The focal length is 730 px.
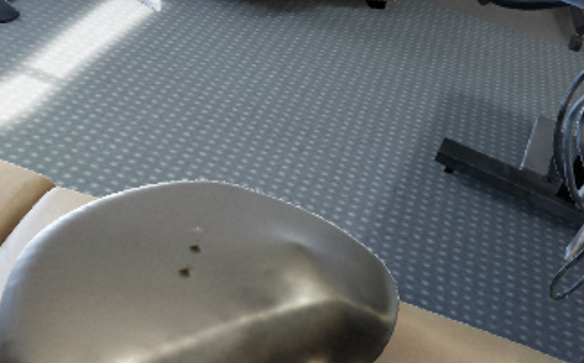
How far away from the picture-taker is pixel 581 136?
1.865ft

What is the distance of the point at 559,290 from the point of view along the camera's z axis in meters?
1.426

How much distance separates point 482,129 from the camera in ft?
6.128

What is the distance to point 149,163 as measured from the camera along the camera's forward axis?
4.758ft

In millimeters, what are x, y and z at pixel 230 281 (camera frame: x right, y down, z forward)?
(-40, 65, 478)

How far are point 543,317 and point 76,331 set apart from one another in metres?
1.101

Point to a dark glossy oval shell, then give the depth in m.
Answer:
(124, 329), 0.441 m

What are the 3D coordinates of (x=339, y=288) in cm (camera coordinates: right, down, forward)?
(3.1, 7.0, 48.4)

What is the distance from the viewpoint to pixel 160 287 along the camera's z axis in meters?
0.472

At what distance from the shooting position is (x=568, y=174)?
1.909 feet

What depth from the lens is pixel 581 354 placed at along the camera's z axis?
1.298 meters

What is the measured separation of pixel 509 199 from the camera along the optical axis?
1640 millimetres
